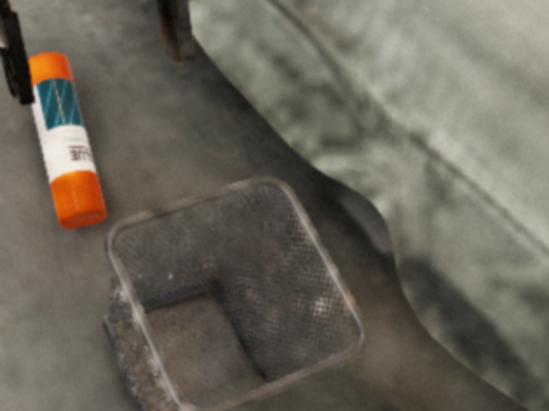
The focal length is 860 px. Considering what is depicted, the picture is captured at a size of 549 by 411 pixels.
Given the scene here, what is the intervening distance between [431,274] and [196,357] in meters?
0.132

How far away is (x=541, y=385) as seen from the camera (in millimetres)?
421

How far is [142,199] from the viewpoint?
499mm

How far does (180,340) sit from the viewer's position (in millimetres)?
467

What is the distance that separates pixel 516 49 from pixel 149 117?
231mm

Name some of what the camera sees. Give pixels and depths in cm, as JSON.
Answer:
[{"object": "orange glue stick", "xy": [60, 122], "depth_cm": 48.2}, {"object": "mesh pen holder", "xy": [201, 361], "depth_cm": 46.3}]

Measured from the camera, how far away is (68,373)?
0.438 metres

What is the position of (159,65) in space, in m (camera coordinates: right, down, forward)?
(-0.075, -0.090, 0.555)

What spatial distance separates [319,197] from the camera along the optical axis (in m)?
0.529

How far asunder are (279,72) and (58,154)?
0.435ft

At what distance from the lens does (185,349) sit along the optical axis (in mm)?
465

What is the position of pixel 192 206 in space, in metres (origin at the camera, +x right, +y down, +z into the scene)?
(-0.038, 0.001, 0.394)

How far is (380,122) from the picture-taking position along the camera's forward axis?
1.444 ft

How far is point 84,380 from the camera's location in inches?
17.26
